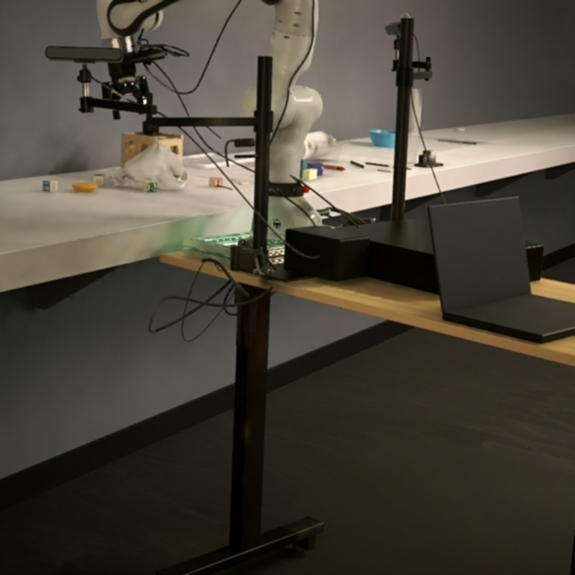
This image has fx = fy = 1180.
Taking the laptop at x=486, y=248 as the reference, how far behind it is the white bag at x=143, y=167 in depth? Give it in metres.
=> 0.99 meters.
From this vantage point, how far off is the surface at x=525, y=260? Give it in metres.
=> 2.61 meters.
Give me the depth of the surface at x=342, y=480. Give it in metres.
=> 4.18 meters.
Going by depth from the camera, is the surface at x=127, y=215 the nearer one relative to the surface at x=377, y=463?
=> Yes.
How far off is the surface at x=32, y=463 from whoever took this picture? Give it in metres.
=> 3.88 meters.
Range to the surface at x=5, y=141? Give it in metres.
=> 3.54 meters.
